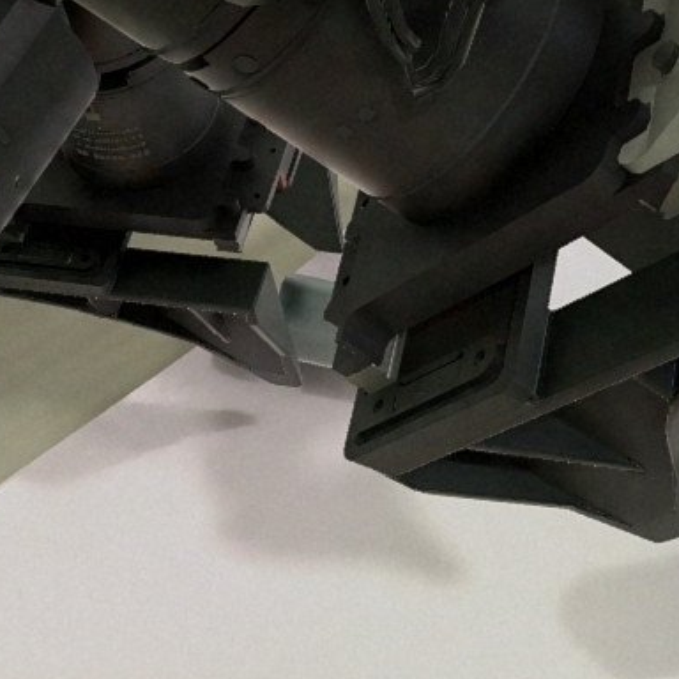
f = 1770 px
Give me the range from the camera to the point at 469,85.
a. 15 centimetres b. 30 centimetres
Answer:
b.
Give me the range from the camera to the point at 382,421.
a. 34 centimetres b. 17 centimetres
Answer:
a.
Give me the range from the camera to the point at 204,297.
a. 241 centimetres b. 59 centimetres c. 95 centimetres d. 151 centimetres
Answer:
b.
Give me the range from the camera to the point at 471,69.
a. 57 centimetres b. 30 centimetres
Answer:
b.
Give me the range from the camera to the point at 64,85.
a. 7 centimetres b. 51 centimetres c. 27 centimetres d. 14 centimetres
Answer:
b.
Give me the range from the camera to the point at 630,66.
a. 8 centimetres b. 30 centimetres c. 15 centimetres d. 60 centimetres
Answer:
b.
